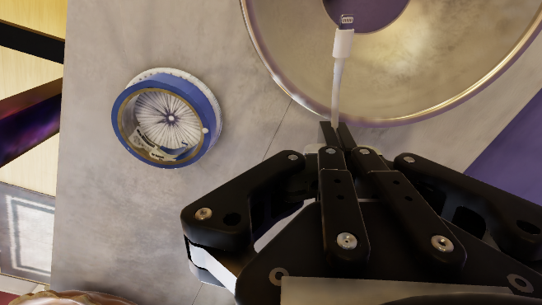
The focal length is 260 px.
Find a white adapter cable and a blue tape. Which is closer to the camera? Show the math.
White adapter cable: at (344, 49), depth ≈ 12.7 cm
Blue tape: at (131, 137), depth ≈ 26.5 cm
Comparison: 12.7 < 26.5
Answer: white adapter cable
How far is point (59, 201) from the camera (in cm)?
34.3
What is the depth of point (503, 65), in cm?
18.0
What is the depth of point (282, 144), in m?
0.299
